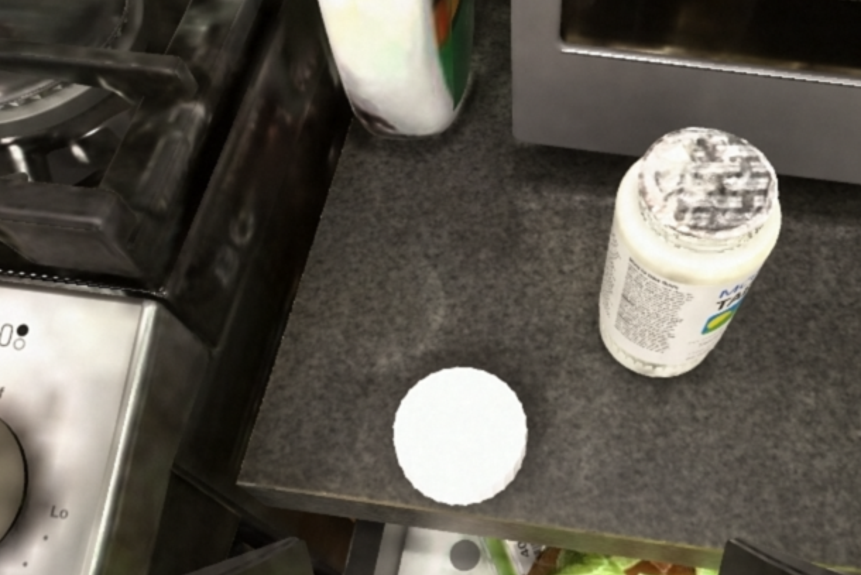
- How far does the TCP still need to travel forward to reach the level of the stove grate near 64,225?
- 11.5 centimeters
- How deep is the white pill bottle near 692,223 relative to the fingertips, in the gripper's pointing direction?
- 11.2 centimeters
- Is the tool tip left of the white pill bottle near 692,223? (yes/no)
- Yes
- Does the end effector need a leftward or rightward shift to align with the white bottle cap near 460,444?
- Left
